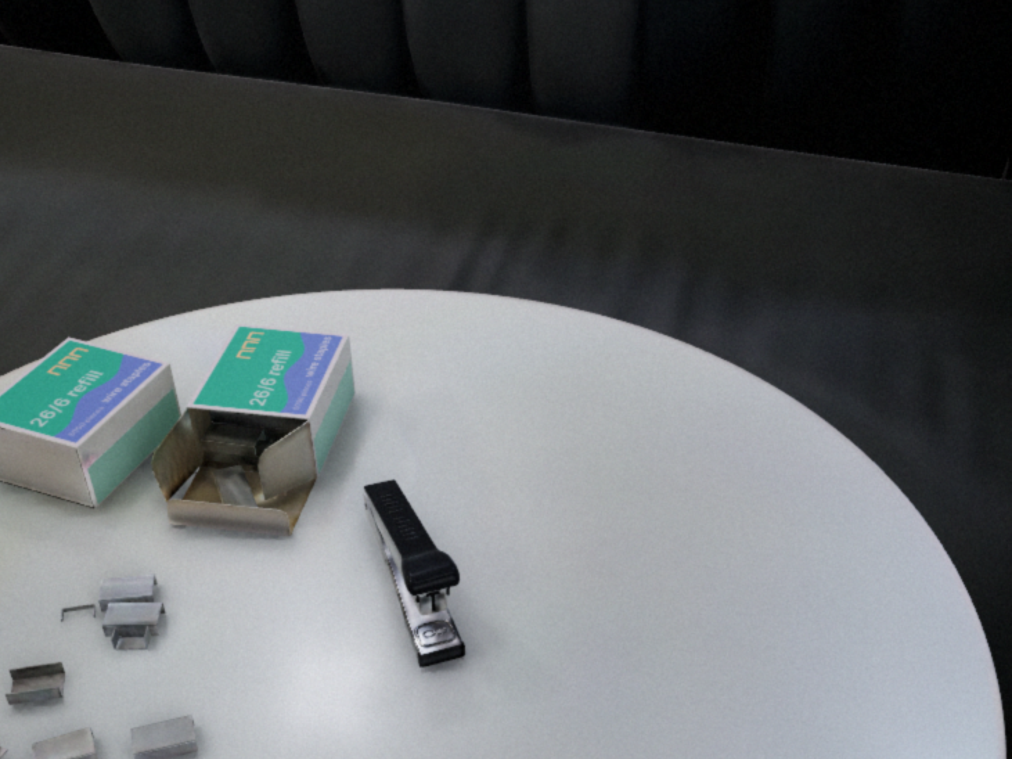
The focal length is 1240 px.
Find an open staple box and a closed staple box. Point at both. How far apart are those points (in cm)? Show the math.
Open staple box: pixel (290, 377), depth ≈ 54.6 cm
Closed staple box: pixel (89, 418), depth ≈ 51.9 cm
Gap in the image plane ≈ 8.0 cm
Depth gap = 54.6 - 51.9 = 2.7 cm
Total distance = √(gap in the image plane² + depth gap²) = √(8.0² + 2.7²) = 8.4 cm
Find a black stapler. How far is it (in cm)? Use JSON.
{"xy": [428, 603], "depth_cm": 45.9}
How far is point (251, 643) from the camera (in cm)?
47.3
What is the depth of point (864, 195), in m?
0.959
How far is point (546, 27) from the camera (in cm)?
99.9
